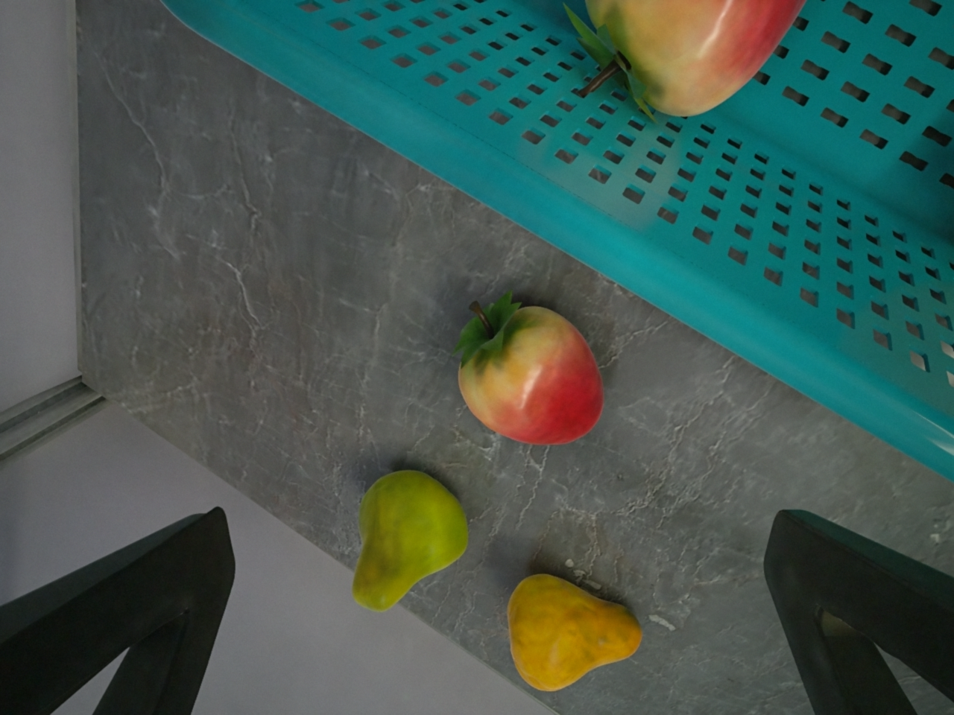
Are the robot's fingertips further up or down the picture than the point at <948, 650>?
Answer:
Up
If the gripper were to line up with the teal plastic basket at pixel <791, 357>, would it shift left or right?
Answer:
Right
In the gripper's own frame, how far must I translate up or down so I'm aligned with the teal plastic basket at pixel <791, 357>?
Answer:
1.3 centimeters up
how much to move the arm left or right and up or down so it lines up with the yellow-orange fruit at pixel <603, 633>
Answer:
7.3 centimeters right, 21.8 centimeters down
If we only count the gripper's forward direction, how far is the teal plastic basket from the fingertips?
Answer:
About 5.0 centimeters
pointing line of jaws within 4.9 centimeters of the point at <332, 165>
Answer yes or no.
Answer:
No
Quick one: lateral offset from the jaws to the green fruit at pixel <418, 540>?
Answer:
3.9 centimeters left
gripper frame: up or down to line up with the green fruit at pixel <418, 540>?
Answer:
Down
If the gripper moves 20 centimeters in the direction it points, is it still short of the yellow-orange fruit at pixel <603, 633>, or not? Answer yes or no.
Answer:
No
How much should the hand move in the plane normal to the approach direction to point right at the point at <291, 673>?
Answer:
15.3 centimeters left, 34.1 centimeters down
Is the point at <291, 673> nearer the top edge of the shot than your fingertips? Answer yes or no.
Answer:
No
